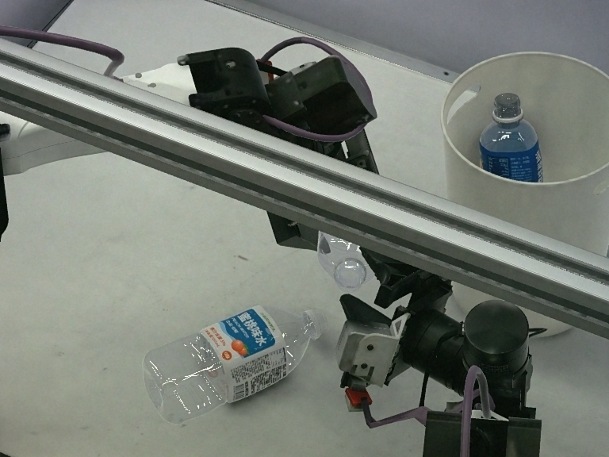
> Could you tell me how far apart the clear plastic bottle at column 250, row 340 and point column 397, row 365 really are? In cm, please.
It's about 29 centimetres.
> Please tell me the depth of the clear plastic bottle at column 250, row 340 as seen from the camera. In cm, please.
Looks like 229 centimetres.
> In the actual world, point column 484, row 72 is how far from point column 407, row 226? In cm, please.
Looks like 112 centimetres.
